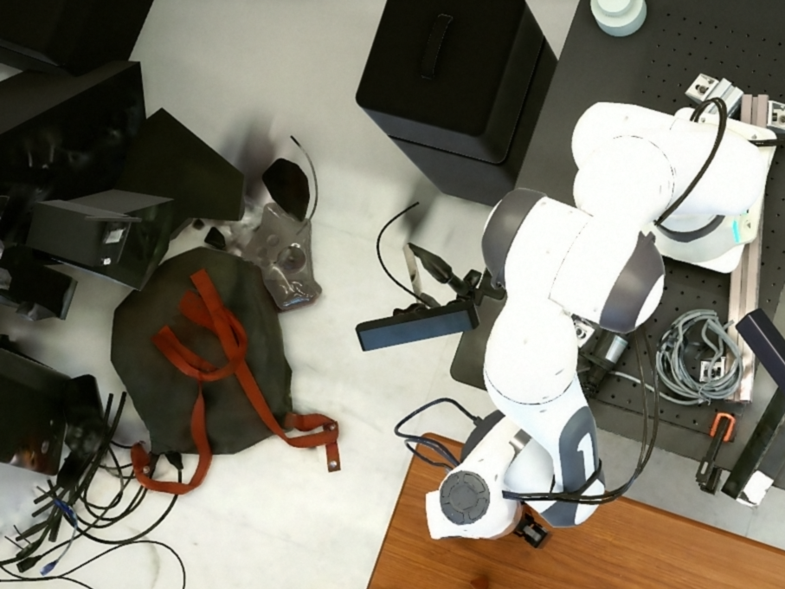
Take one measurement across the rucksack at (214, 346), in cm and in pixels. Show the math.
Physical size ≈ 40.6 cm
Edge pixels: (194, 247), (236, 452)
Size in pixels = √((236 - 194)² + (452 - 247)²) = 209 px
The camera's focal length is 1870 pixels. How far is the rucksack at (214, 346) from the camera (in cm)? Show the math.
Distance from the camera = focal length × physical size / size in pixels = 1870 × 40.6 / 209 = 363.3 cm
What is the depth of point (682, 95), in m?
2.829
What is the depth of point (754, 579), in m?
2.680
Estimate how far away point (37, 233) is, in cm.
329.5
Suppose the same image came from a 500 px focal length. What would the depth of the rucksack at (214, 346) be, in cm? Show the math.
Distance from the camera = focal length × physical size / size in pixels = 500 × 40.6 / 209 = 97.1 cm
